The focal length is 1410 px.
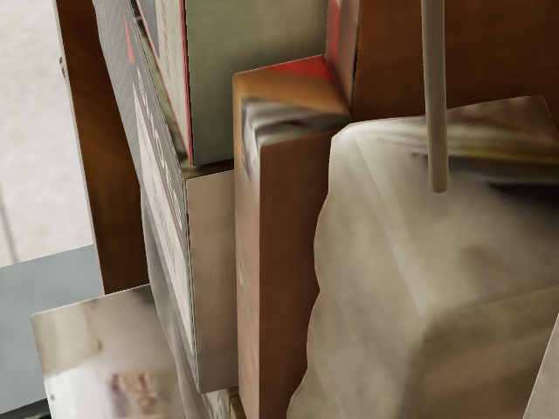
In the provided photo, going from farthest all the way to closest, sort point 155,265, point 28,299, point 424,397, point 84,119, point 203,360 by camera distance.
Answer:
point 28,299
point 84,119
point 155,265
point 203,360
point 424,397

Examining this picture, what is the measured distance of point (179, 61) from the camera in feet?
1.206

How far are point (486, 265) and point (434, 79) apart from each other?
5.1cm

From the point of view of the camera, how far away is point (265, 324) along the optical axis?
0.410m

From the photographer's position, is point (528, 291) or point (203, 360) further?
point (203, 360)

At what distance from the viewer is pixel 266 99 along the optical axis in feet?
1.142

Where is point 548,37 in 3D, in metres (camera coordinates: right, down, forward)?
(0.067, -0.042, 0.348)

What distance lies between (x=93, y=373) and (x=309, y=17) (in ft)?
1.170

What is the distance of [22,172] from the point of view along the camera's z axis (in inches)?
64.06

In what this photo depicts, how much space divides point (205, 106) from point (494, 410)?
0.360 feet

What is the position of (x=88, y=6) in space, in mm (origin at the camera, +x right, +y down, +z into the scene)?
(-92, -98, 682)

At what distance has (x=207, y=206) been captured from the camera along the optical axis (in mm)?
405

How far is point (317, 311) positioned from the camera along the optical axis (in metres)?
0.388

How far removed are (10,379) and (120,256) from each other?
65.6 cm

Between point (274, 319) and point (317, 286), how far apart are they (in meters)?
0.018

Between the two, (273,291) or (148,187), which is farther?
(148,187)

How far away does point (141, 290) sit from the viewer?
70.4 cm

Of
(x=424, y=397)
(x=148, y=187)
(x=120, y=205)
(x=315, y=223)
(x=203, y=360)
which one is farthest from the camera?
(x=120, y=205)

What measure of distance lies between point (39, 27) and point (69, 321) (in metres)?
1.118

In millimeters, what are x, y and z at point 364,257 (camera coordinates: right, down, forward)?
(20, 11, 326)

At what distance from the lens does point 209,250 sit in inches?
16.67

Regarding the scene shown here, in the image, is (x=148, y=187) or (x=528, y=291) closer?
(x=528, y=291)

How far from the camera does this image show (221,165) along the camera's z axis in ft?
1.295
